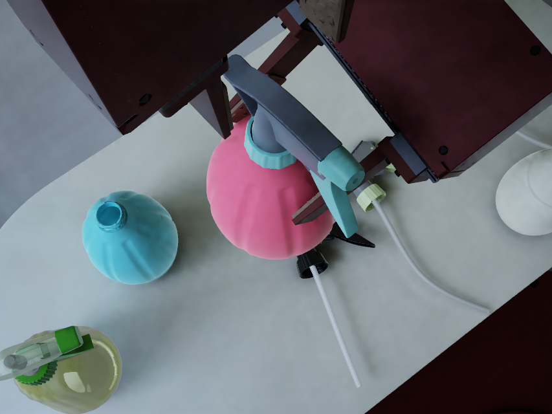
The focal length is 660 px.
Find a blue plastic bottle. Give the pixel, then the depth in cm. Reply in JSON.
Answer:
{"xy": [147, 245], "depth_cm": 61.4}

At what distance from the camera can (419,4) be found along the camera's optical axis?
1.033 ft

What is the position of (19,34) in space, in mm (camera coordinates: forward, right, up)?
(1238, -483, 324)

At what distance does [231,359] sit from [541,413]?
0.42 metres

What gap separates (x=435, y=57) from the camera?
31.4 centimetres

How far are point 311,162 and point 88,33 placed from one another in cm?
17.1

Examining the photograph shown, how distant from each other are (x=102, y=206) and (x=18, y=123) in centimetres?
69.7

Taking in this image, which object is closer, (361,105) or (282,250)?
(282,250)

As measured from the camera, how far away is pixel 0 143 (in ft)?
3.87

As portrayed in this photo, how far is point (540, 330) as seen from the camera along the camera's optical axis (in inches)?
33.58

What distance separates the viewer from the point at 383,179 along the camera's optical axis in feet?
2.40

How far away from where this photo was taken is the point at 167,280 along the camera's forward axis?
27.64 inches

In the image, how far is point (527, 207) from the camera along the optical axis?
644mm

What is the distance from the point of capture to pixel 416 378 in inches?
32.98

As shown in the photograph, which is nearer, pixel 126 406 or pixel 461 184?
pixel 126 406

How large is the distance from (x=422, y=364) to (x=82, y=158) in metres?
0.74

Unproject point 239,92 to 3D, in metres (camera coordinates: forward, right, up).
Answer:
(0.321, -0.018, 0.056)

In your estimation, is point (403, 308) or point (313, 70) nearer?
point (403, 308)
